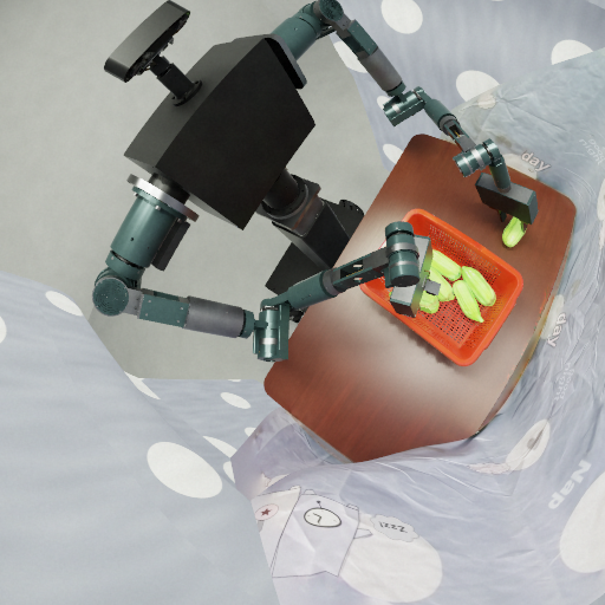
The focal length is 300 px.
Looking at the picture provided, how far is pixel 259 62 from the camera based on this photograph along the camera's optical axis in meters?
0.429

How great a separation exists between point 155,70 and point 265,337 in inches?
21.99

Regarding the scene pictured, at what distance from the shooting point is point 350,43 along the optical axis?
0.546m

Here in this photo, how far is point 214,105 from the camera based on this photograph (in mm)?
423

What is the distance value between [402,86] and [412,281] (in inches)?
22.93

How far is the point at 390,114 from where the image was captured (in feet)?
2.309

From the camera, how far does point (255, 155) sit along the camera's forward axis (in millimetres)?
557

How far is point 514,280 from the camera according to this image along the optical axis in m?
0.592

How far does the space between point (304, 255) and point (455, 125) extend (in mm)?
1011

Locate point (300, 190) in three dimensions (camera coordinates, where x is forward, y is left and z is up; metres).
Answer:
(0.777, 0.005, 0.299)

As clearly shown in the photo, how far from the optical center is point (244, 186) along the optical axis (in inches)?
22.77

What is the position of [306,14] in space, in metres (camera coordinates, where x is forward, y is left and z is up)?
(0.472, -0.009, 0.656)

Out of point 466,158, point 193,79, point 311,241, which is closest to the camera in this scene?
point 193,79

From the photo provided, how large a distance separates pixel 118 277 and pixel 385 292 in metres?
0.647

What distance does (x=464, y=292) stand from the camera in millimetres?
678

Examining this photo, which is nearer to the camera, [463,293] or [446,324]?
[463,293]

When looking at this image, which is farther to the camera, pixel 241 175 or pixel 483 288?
pixel 483 288

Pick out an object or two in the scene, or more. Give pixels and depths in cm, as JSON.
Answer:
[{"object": "green bitter melon", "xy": [509, 231], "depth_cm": 66.4}]
